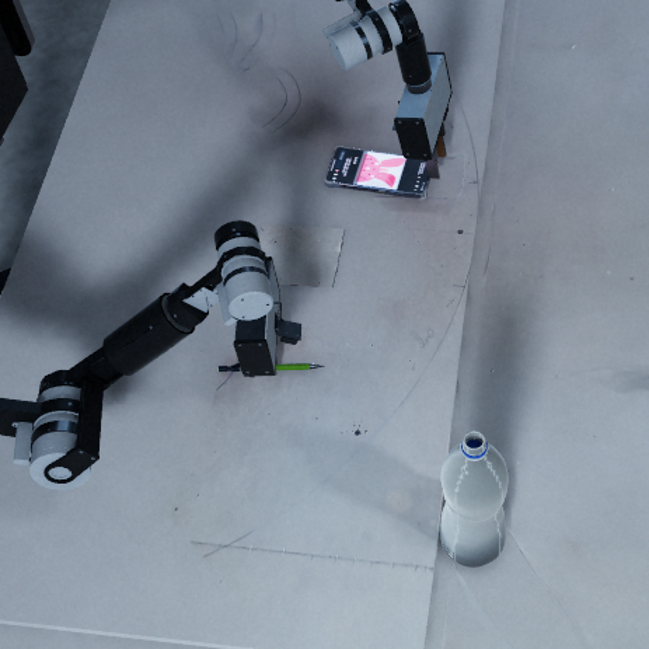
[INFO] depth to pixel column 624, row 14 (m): 2.2
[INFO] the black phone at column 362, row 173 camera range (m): 2.0
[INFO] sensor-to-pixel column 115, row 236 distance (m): 2.0
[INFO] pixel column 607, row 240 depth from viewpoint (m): 1.9
